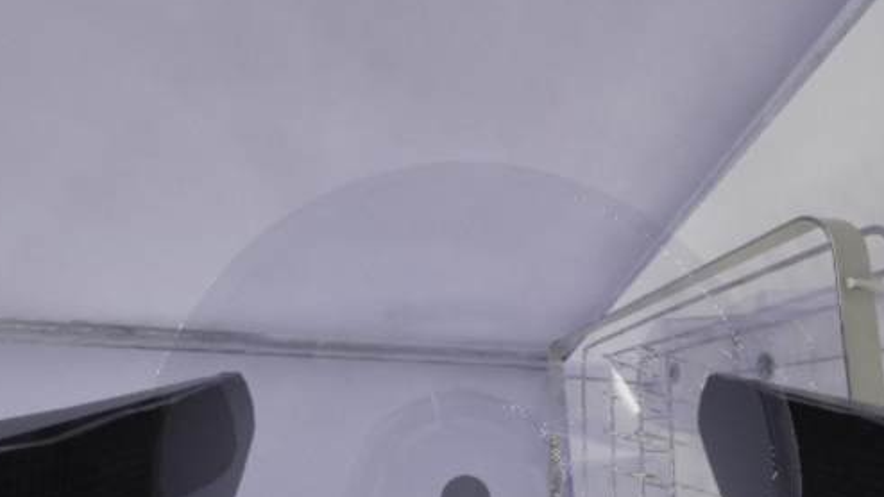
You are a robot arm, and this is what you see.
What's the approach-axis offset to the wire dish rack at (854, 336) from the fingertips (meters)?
0.080 meters

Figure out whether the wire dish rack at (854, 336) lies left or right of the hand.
right

